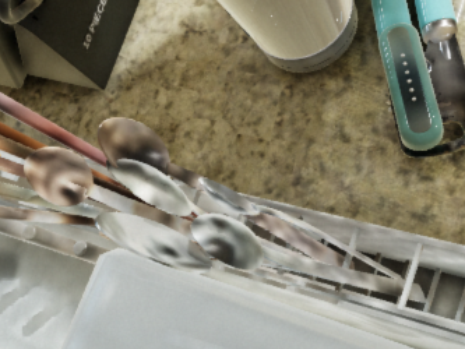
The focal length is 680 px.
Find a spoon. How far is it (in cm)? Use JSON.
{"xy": [117, 137], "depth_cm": 30.1}
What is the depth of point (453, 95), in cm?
44.5
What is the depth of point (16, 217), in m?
0.336
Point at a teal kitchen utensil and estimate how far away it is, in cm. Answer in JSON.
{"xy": [422, 84], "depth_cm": 42.3}
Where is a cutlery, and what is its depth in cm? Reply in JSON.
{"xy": [155, 244], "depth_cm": 29.5}
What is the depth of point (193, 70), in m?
0.554
